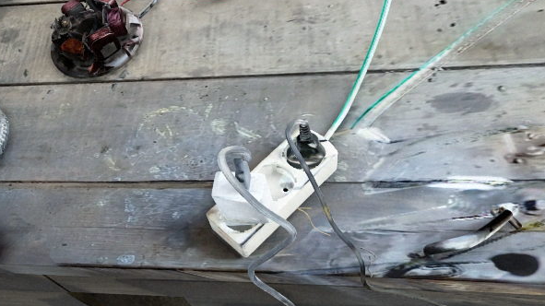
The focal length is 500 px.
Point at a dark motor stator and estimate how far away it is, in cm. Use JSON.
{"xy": [100, 51], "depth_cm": 58.2}
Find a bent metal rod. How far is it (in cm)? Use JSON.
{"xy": [497, 225], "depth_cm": 43.0}
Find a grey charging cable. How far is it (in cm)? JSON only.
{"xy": [291, 230], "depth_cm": 38.0}
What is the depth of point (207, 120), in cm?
54.5
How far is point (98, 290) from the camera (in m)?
0.557
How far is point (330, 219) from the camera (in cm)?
40.2
